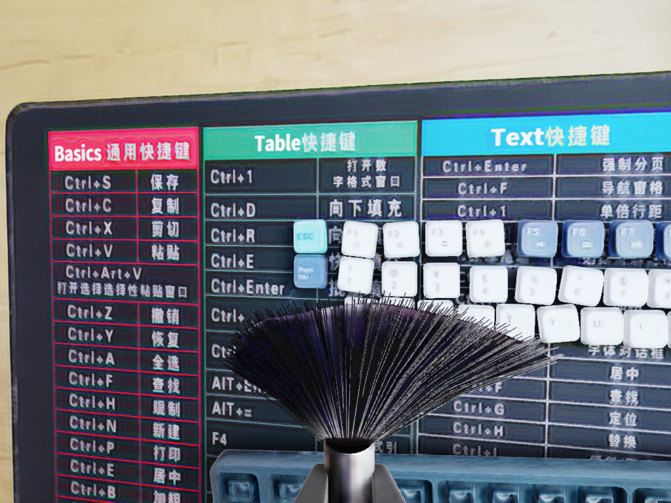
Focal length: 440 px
What's the camera's distance to the esc keycap near (307, 232)? Report lengths in millimetres.

221

Check which of the spot at pixel (216, 446) and the spot at pixel (338, 436) is farther from the camera.

spot at pixel (216, 446)

The fan brush near (329, 380) — depth? Report lengths in millimetres.

85

how far is it the esc keycap near (307, 232) to the fan brush near (329, 380)
Report lengths in millimetres.

141

